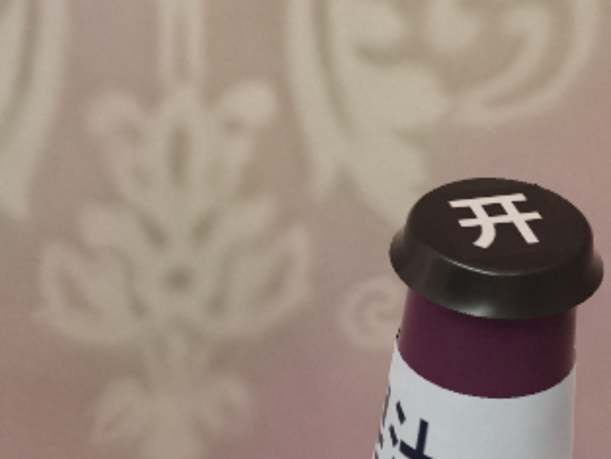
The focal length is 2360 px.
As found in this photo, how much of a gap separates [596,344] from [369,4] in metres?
0.105

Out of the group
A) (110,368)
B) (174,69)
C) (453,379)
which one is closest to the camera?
(453,379)

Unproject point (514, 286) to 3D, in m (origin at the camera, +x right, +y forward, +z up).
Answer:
(0.029, 0.332, -0.008)

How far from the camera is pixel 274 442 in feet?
1.670

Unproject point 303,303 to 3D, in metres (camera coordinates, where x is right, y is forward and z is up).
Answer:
(0.000, 0.492, -0.015)

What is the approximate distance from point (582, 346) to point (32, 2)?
6.01 inches

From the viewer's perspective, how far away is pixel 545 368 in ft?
1.127

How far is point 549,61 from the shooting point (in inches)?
18.82

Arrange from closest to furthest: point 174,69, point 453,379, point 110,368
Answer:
point 453,379
point 174,69
point 110,368

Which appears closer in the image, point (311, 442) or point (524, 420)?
point (524, 420)

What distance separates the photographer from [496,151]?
0.486 metres

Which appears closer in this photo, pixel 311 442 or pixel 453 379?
pixel 453 379

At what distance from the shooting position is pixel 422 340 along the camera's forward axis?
34.5cm

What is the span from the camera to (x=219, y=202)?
47.4 cm

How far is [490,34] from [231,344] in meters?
0.085

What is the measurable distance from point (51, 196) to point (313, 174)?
53 millimetres

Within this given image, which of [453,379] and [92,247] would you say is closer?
[453,379]

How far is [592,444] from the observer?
1.752 feet

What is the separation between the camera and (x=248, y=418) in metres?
0.504

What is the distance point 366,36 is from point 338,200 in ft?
0.121

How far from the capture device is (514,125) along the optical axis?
0.484 meters

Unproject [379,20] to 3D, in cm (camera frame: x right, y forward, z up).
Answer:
(1.5, 46.2, 4.1)

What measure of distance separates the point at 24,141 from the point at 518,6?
0.101 meters
